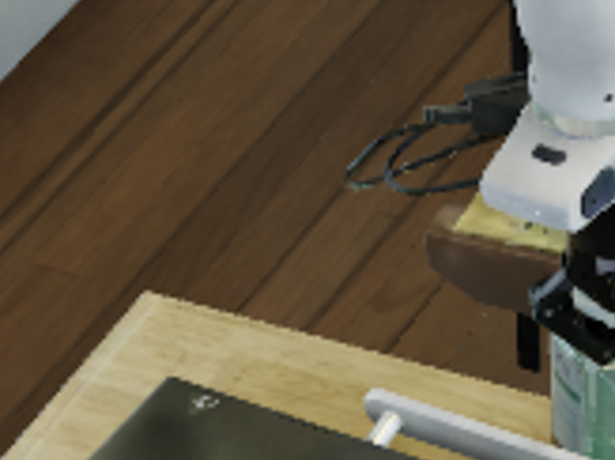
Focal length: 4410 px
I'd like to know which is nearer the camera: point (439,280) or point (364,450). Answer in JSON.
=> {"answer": "point (364,450)"}
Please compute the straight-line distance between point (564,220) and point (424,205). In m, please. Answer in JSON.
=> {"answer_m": 2.11}
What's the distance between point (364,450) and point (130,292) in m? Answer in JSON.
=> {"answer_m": 2.02}
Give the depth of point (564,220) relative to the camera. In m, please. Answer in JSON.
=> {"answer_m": 2.39}
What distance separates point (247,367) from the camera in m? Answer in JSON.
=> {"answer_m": 2.80}
